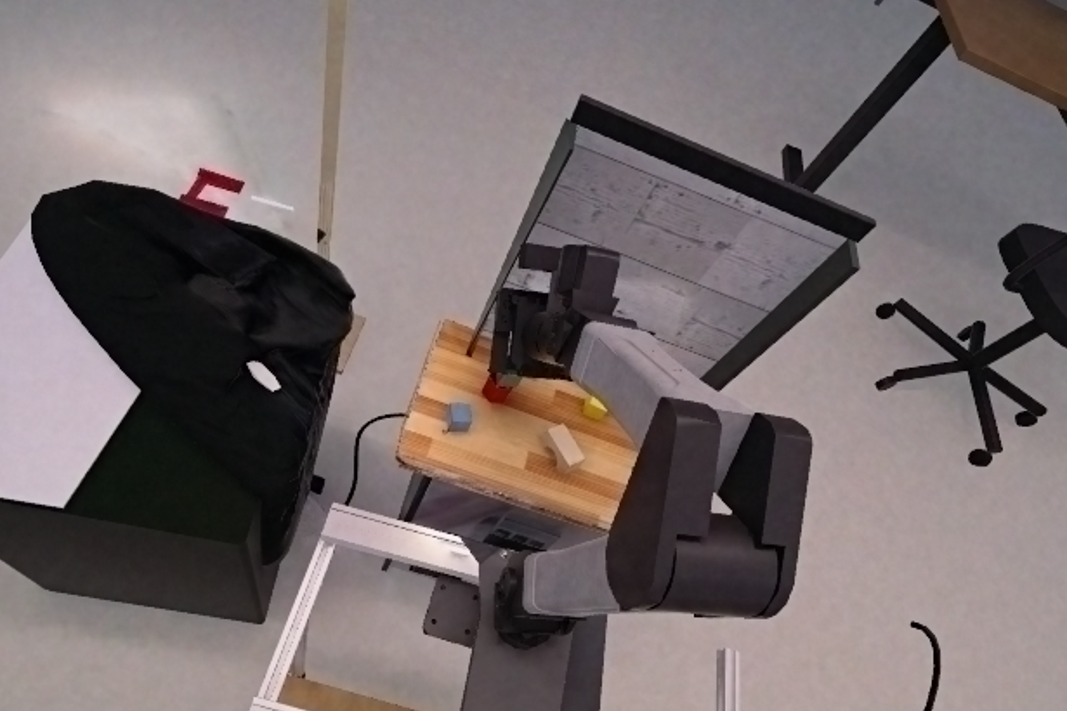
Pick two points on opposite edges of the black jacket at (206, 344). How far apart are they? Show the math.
True span ~ 32.5 cm
Edge pixels: (142, 393), (322, 258)
Apparent span = sqrt((322 - 142)**2 + (393 - 258)**2) = 225 px
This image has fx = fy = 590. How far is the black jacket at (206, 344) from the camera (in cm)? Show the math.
Depth = focal length * true span / apparent span = 590 * 32.5 / 225 = 85.2 cm
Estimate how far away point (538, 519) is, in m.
0.852
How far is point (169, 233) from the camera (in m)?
0.837
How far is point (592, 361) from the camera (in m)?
0.487
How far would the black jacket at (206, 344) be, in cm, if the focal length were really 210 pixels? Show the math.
Depth = focal length * true span / apparent span = 210 * 32.5 / 225 = 30.3 cm
